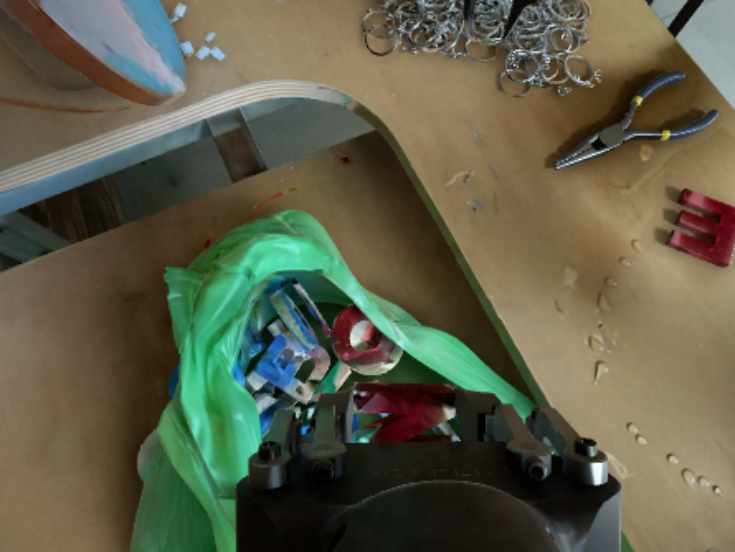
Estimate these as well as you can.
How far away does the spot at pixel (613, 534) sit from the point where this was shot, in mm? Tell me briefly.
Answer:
104mm or so.
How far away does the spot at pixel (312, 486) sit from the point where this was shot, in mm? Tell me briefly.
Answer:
111mm or so.
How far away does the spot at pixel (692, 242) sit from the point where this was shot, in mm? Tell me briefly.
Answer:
286mm or so.
